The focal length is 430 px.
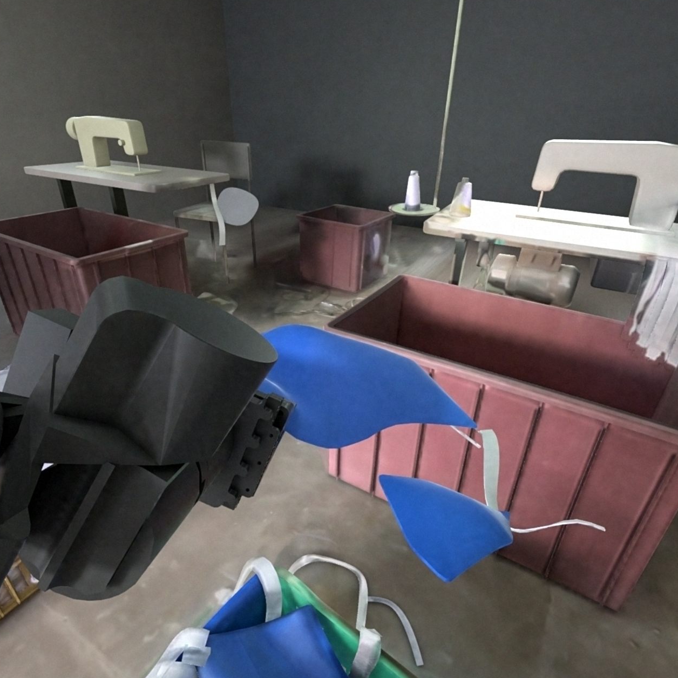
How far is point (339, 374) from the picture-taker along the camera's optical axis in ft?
1.363

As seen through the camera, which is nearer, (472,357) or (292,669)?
(292,669)

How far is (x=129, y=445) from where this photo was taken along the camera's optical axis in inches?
5.92

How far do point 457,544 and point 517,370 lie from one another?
1.305 metres

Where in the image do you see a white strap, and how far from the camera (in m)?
[362,584], 1.052 m

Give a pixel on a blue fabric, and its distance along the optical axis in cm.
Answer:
(372, 386), 40.9 cm

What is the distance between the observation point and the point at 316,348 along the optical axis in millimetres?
441

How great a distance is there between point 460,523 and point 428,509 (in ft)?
0.073

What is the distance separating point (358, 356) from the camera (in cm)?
43.7

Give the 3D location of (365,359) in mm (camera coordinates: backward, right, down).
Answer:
(-436, 27, 21)

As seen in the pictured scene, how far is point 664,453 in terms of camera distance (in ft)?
2.708

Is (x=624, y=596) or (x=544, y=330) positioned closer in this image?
(x=624, y=596)

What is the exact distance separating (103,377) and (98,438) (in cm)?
2.1

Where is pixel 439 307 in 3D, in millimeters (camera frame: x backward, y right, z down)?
(-1477, 348, -107)

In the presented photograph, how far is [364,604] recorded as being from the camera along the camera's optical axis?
0.978 metres

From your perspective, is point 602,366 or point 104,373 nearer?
point 104,373

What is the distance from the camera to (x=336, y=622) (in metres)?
0.745

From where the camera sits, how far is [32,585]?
3.374ft

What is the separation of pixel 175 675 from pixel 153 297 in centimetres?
73.5
